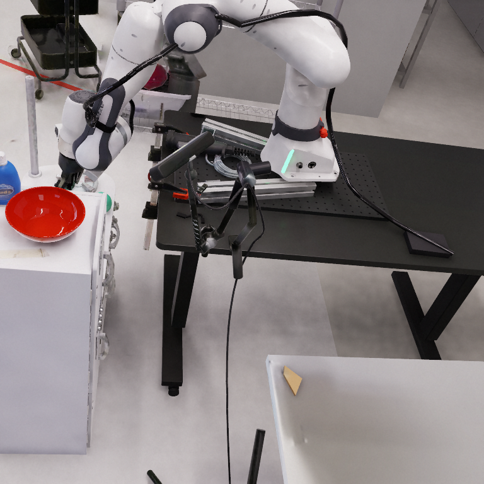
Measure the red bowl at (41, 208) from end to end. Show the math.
True size ≈ 16.0 cm
Endpoints: (5, 214), (85, 214)
Size in pixels = 85 - 5 = 80 px
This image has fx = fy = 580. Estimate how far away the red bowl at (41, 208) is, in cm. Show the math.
Depth = focal length * true size / size in pixels = 580 * 16.0 / 80 = 116.0 cm
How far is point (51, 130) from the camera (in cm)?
284.9
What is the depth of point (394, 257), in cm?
151.4
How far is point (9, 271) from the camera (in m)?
1.163
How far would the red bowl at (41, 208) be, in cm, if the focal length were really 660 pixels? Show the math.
Depth = focal length * true size / size in pixels = 660 * 16.0 / 80 = 132.0 cm
